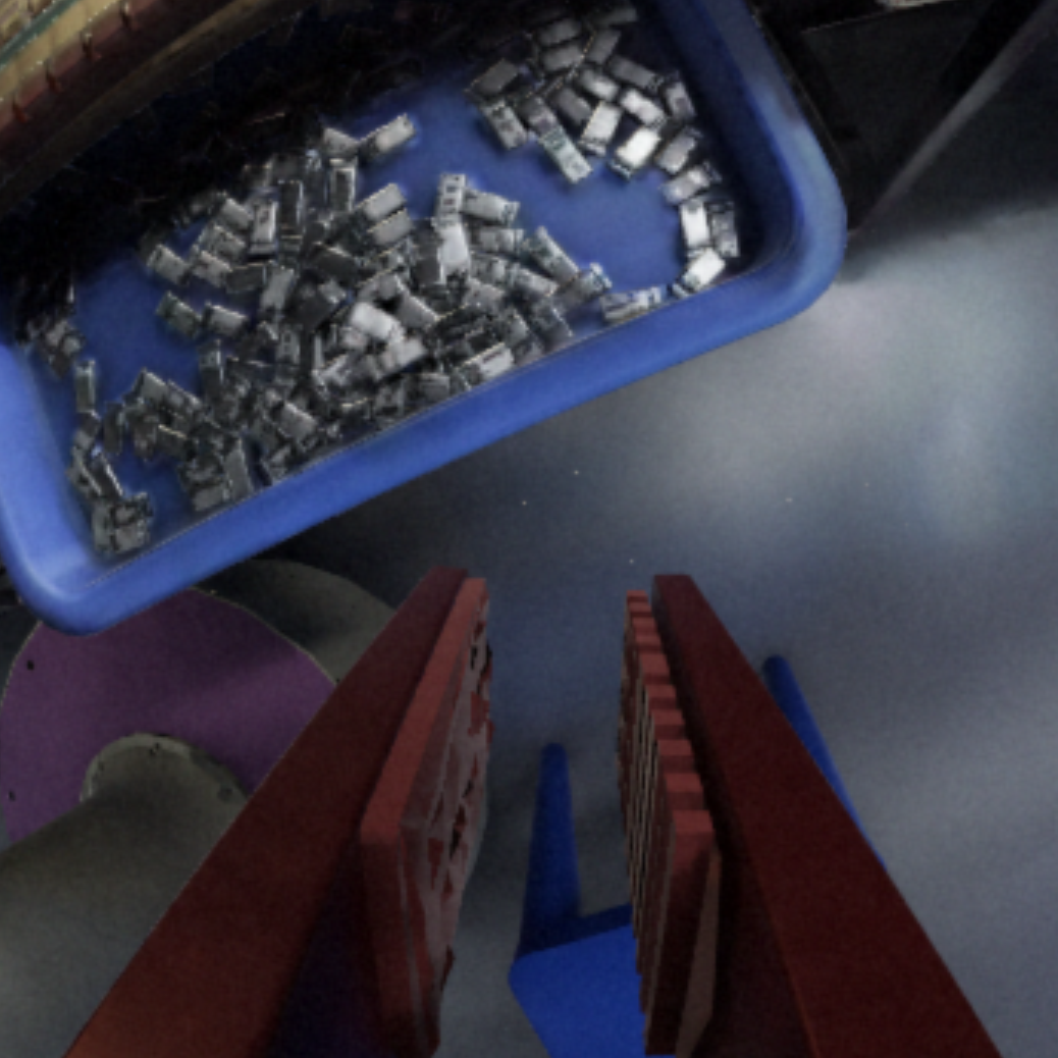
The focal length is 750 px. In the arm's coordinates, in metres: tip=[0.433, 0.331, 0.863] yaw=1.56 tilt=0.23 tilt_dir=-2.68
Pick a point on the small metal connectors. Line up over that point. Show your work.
Small metal connectors: at (359, 399)
Going straight down, the gripper lands at: (638, 517)
Error right in the image ≈ -0.073 m
Error up in the image ≈ 0.045 m
Image right, in the arm's axes = (cos(yaw), sin(yaw)) = (cos(1.56), sin(1.56)) = (0.011, 1.000)
Image up, in the arm's axes = (-sin(yaw), cos(yaw)) = (-1.000, 0.011)
Move = error right * image right + error up * image up = -0.073 * (0.011, 1.000) + 0.045 * (-1.000, 0.011) = (-0.046, -0.073) m
Target = tip + move = (0.433, 0.331) + (-0.046, -0.073) = (0.387, 0.258) m
Length of the move = sqrt((-0.046)^2 + (-0.073)^2) = 0.086 m
Lined up to begin with (within 0.02 m)? 0.086 >= 0.02, so no
